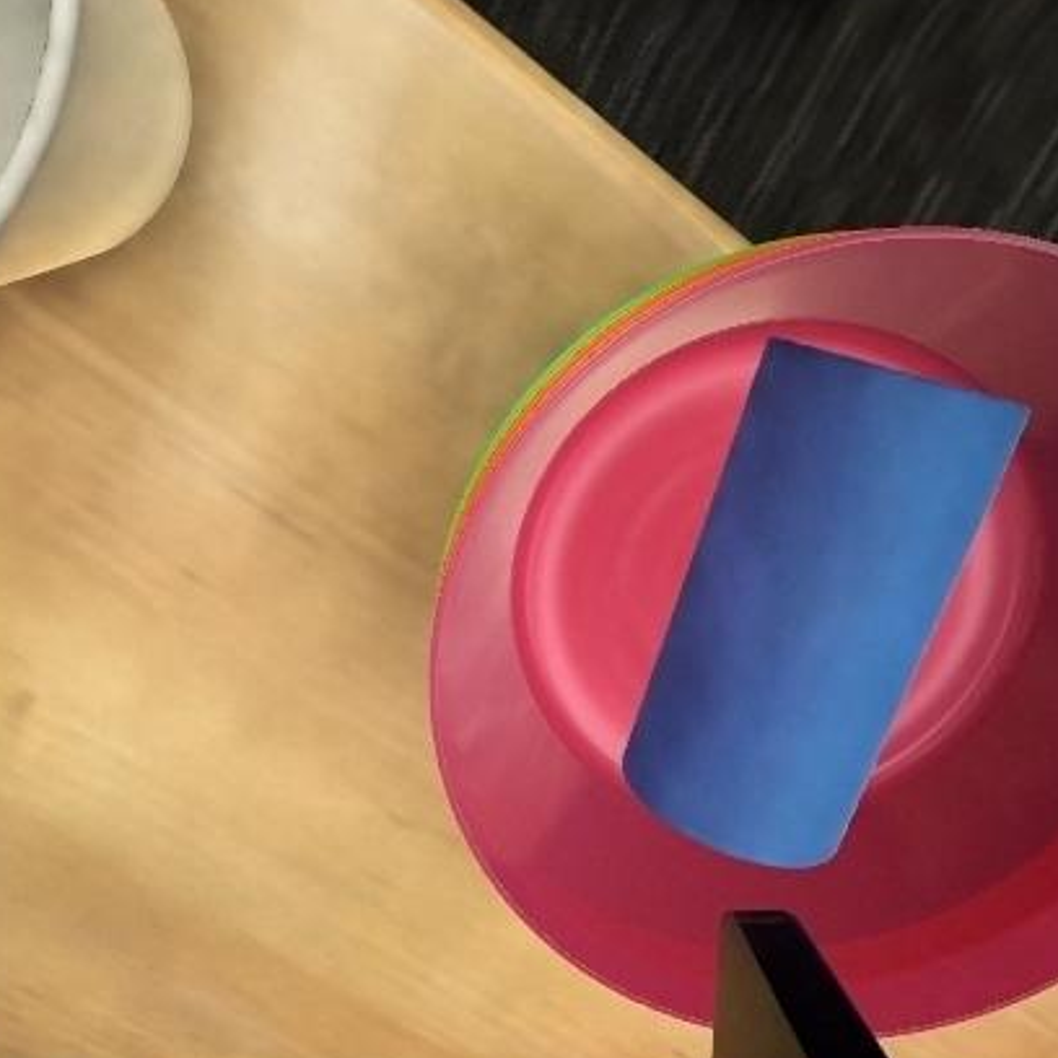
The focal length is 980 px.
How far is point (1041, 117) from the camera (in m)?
1.092
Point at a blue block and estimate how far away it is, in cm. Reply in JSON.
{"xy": [792, 613], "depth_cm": 14.1}
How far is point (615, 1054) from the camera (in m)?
0.242
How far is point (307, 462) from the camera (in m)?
0.193
